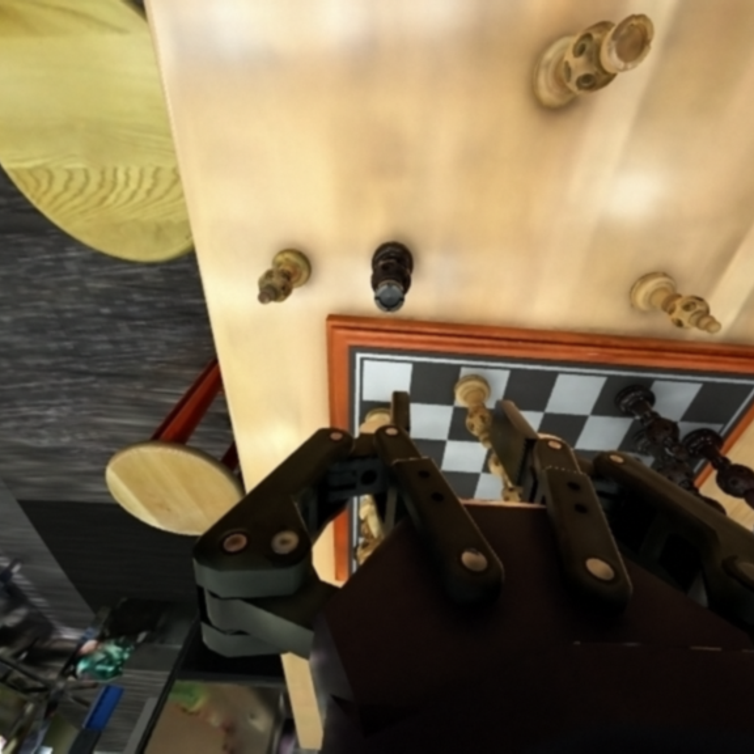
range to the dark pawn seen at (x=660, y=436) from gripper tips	18.7 cm
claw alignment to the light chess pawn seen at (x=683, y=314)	right 15.9 cm, up 3.2 cm
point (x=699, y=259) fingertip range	23.6 cm
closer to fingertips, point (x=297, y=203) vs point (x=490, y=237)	point (x=490, y=237)
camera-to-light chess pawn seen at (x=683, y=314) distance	22.8 cm
